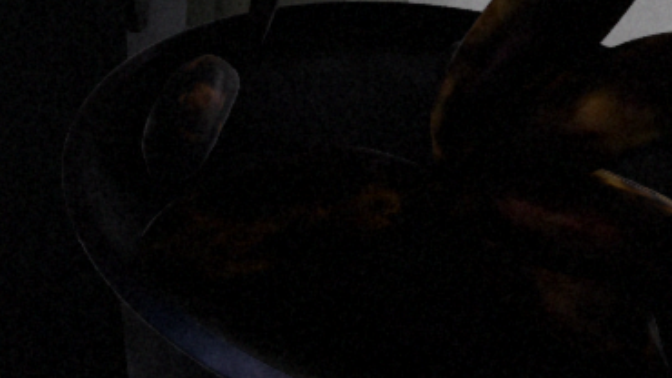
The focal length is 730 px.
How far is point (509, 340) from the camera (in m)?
0.193
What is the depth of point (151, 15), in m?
0.458
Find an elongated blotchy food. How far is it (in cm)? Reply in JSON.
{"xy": [200, 122], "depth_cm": 25.3}
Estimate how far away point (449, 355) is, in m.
0.189
